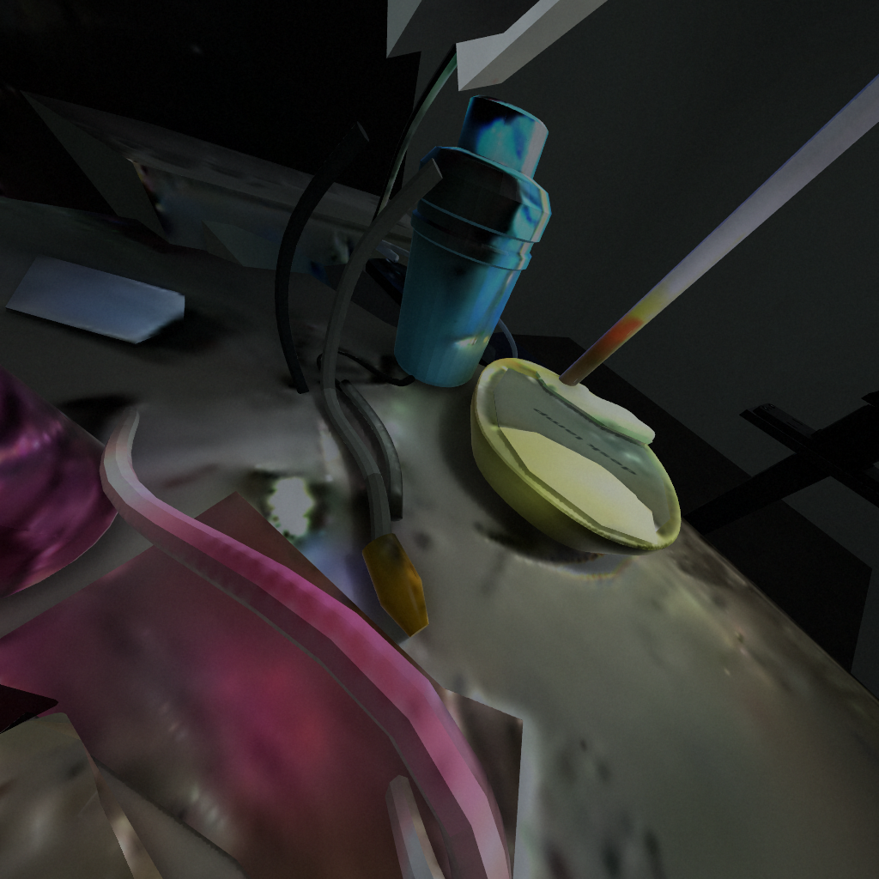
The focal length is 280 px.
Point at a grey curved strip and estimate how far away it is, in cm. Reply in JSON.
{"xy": [403, 205], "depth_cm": 14.5}
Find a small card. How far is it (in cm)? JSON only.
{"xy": [138, 308], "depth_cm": 19.3}
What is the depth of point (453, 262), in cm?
16.7
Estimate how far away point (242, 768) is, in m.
0.08
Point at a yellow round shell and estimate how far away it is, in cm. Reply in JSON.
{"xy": [560, 444], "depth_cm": 17.0}
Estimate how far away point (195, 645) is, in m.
0.09
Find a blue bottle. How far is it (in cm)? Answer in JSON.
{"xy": [473, 204], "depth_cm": 14.6}
